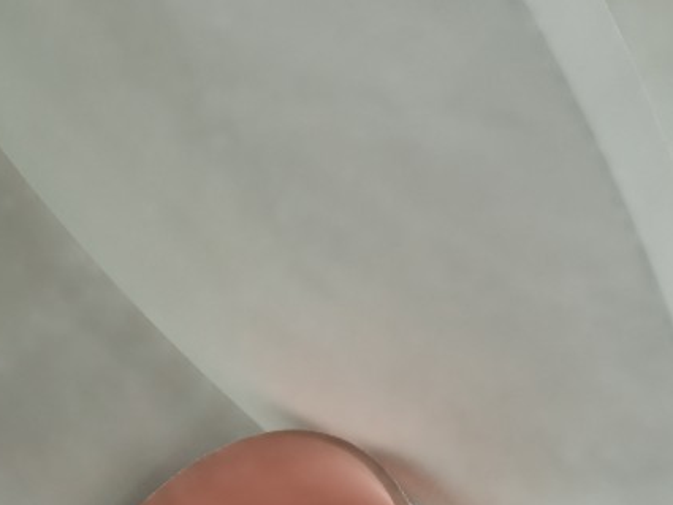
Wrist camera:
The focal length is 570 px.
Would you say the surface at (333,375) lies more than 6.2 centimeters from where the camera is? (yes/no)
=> Yes.
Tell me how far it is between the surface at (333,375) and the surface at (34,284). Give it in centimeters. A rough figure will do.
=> 13 centimeters.
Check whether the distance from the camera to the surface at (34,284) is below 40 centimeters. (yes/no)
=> Yes.
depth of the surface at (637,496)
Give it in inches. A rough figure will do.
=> 3 inches.
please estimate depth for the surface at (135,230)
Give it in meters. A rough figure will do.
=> 0.13 meters.
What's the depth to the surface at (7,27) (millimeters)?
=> 91 millimeters.
